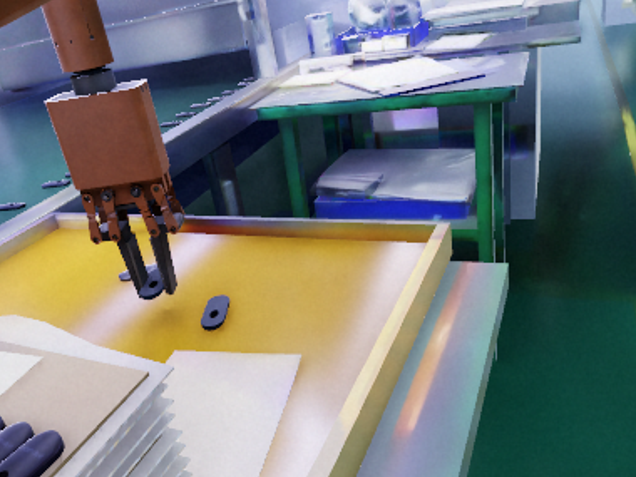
What's the extra depth of point [352, 241] beyond point [84, 372] in meters?
0.349
Distance from camera: which is greater, point [196, 394] or the cardboard sheet at pixel [77, 400]?
point [196, 394]
What's the extra depth of point [59, 226] beyond point [57, 389] in meters?
0.558
